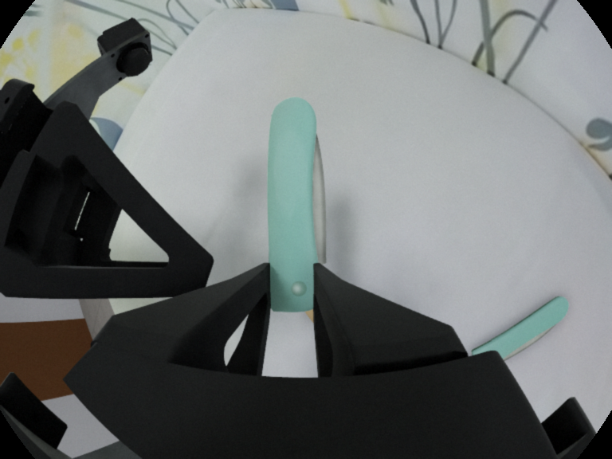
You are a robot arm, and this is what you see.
I want to know how far the surface at 97,269 is from the camera.
2 inches.
In this picture, how far from the camera is the green folding knife located at 293,271?
4 inches.
am i right that the surface at 339,284 is further from camera than the surface at 292,150
No.
At what distance from the camera does the surface at 278,253 appear?
4 inches.
For my depth test, please say which of the surface at 107,211 and the surface at 247,308 is the farther object.
The surface at 107,211.
